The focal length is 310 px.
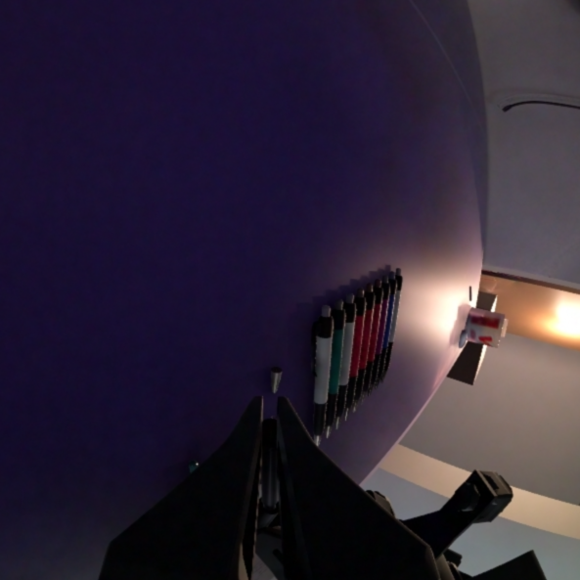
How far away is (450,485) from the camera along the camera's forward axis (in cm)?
130.9

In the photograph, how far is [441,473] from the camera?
1.409m

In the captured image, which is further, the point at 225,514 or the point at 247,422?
the point at 247,422

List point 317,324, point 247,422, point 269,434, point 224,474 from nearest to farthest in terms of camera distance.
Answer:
1. point 224,474
2. point 247,422
3. point 269,434
4. point 317,324

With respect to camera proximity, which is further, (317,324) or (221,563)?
(317,324)

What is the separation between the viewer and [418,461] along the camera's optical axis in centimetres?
154.1

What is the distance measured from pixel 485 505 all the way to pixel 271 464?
127 millimetres

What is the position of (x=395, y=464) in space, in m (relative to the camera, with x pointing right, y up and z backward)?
(0.633, -1.031, -1.540)

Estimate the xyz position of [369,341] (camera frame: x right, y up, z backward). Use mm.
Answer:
(76, -49, -282)

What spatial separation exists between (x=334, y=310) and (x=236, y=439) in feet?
0.577

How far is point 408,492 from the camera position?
4.609ft

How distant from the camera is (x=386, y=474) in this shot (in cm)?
149.5

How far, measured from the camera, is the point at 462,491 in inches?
4.98

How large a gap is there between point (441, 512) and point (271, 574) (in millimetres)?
287

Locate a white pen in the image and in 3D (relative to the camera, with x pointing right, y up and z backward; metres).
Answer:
[324, 343], at (0.026, -0.040, -0.226)

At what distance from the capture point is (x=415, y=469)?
1473 mm

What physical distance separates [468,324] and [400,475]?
43.39 inches

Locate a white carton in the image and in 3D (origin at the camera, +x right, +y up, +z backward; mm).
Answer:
(493, 323), at (658, -103, -834)

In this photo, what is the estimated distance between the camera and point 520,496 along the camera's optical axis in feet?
3.591
